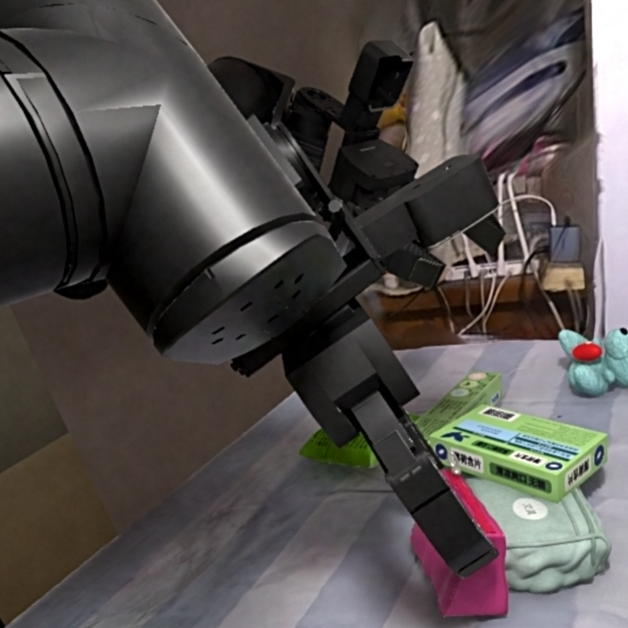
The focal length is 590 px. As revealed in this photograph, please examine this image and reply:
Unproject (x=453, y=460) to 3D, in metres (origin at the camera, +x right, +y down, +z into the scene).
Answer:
(0.119, 0.124, 0.470)

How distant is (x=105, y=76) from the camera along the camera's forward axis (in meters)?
0.202

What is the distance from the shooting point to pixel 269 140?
0.311 m

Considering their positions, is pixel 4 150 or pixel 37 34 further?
pixel 37 34

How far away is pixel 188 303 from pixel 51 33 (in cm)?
8.8

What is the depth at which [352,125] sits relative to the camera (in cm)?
60.5

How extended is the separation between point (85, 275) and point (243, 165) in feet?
0.210

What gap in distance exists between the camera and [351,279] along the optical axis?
0.327m

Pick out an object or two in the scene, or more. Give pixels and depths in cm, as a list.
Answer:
- teal plush bear (625, 359): 58.6 cm
- green flat medicine box (548, 458): 41.1 cm

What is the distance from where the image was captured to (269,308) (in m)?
0.234

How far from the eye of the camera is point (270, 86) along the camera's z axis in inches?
28.19

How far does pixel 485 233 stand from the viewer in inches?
23.74

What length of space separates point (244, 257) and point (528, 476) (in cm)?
31.0

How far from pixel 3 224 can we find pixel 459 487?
0.315 meters

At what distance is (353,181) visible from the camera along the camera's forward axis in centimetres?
58.5

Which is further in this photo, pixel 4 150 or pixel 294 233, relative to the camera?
pixel 294 233

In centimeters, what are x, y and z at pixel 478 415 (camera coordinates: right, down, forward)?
(14.9, 9.2, 50.6)

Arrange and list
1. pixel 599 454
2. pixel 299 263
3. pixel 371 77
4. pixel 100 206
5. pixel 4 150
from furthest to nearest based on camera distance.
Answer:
pixel 371 77 > pixel 599 454 > pixel 299 263 > pixel 100 206 > pixel 4 150
